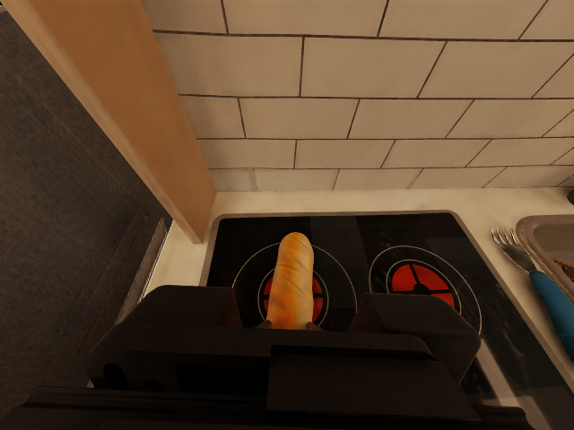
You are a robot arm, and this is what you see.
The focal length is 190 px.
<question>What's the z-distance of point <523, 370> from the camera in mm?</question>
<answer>141</answer>
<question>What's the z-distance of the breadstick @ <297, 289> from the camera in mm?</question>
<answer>138</answer>
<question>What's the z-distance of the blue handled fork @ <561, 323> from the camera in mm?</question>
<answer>153</answer>
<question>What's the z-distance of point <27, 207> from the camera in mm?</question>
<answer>211</answer>
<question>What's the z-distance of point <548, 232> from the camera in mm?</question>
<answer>232</answer>
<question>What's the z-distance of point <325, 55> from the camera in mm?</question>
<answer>138</answer>
